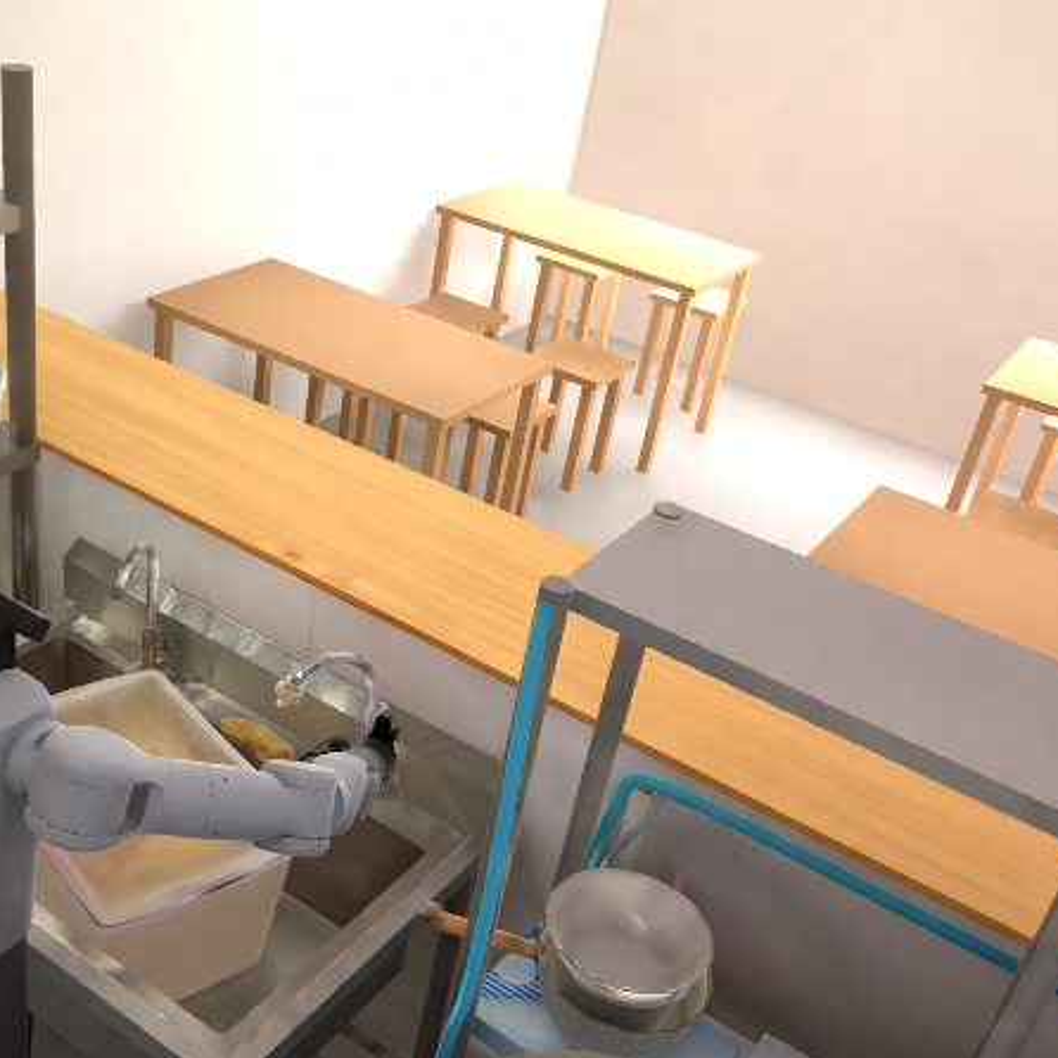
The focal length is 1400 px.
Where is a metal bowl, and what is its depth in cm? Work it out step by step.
Position in the image: (615, 914)
Endpoints: (549, 896), (704, 974)
Apparent span = √((704 - 549)² + (974 - 896)²) = 174 px
Physical span ≈ 22.6 cm
Distance = focal length · physical span / apparent span = 1400 · 22.6 / 174 = 181.8 cm
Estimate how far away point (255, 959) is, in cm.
233.4
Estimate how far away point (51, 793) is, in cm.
160.9
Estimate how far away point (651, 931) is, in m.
1.99
